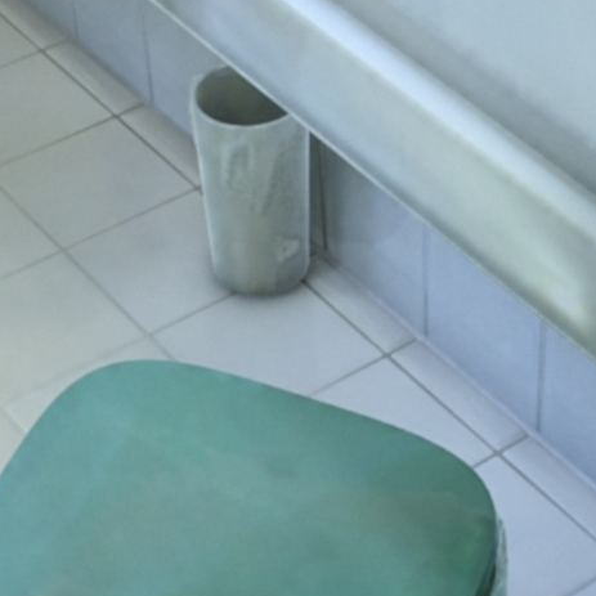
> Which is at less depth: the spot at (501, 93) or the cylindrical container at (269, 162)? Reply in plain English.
The spot at (501, 93) is closer.
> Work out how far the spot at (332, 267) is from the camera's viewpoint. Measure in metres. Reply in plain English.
Around 1.41 m.
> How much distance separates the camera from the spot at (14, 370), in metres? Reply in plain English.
Roughly 1.35 m.
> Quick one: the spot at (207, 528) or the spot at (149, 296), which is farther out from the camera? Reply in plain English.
The spot at (149, 296) is farther.
